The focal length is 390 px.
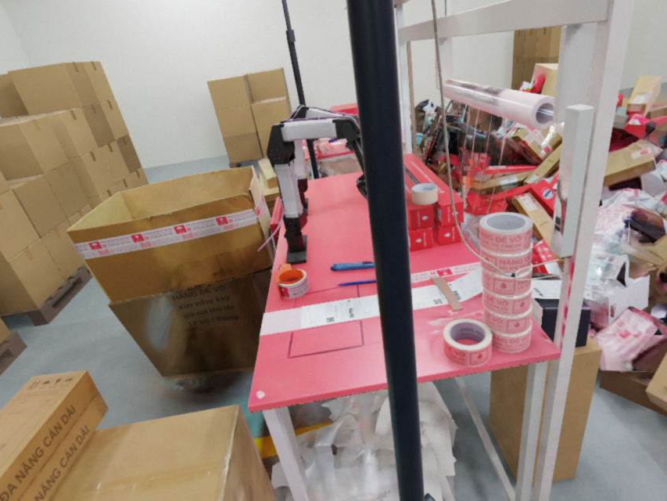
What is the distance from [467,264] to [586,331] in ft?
1.249

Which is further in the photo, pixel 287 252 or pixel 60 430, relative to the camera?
pixel 287 252

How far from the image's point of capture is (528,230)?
73.8 centimetres

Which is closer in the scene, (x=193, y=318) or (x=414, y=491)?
(x=414, y=491)

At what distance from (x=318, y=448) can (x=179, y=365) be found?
99.4 centimetres

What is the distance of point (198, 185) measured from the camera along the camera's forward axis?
2245 millimetres

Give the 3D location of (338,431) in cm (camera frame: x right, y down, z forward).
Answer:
(2.6, 78.2, 167.5)

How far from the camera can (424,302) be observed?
3.518 ft

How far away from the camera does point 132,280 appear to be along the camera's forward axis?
1.811 metres

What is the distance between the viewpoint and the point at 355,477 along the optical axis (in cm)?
149.2

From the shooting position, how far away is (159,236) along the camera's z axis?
170.6cm

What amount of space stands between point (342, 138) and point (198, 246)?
91.8cm

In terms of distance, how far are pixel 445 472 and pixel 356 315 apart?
82.8 cm

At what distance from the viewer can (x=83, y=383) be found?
121.2cm

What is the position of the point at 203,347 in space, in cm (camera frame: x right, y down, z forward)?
(-69.7, 52.4, 212.6)

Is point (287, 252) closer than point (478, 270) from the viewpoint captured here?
No

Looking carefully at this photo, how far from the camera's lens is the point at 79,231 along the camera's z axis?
1.654 metres

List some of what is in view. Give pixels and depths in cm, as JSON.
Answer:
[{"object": "large open brown carton", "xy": [157, 232], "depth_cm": 169.5}, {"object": "orange tape dispenser", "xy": [295, 286], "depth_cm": 118.4}, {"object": "black tripod stand", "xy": [388, 225], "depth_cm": 35.7}]
